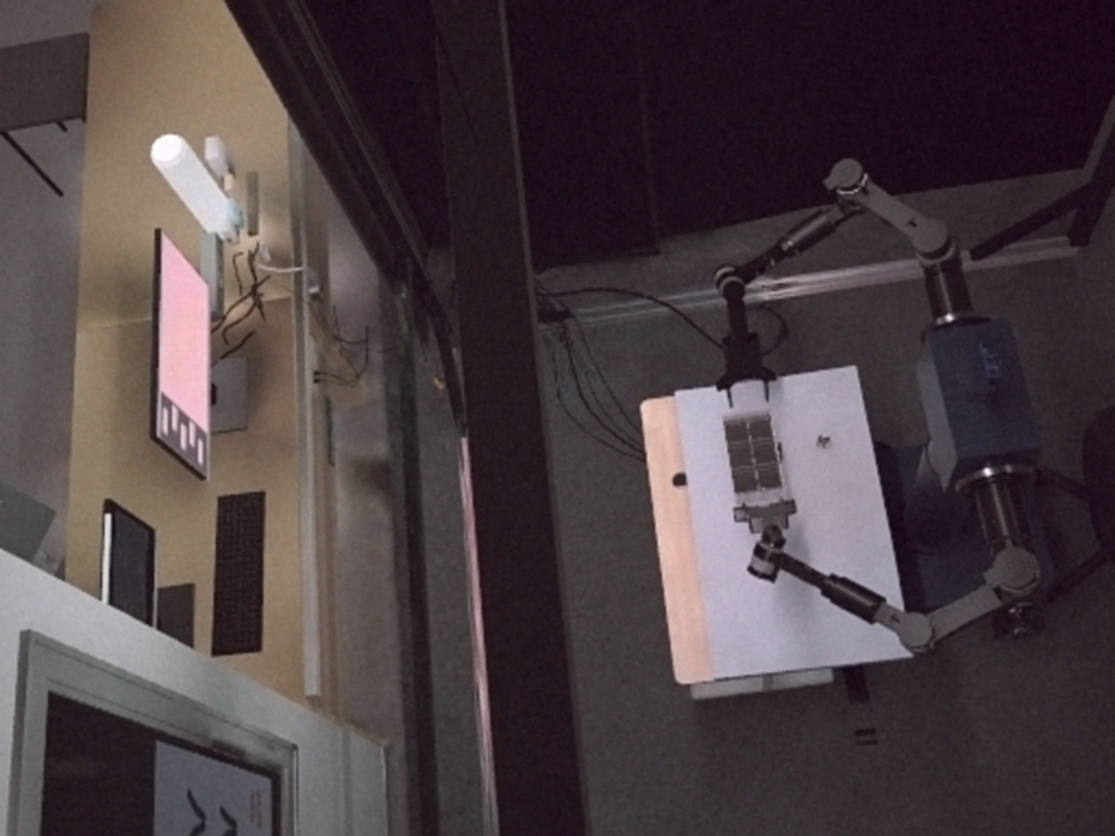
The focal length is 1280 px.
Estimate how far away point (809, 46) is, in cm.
358.0
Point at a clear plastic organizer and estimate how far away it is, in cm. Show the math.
Location: (743, 436)
Endpoints: (747, 409), (763, 504)
Apparent size = sqrt((763 - 747)**2 + (504 - 409)**2) = 96 px
True size ~ 25.2 cm
Depth = focal length * true size / apparent size = 1280 * 25.2 / 96 = 336.0 cm
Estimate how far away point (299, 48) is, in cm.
291.0
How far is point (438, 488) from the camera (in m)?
4.194
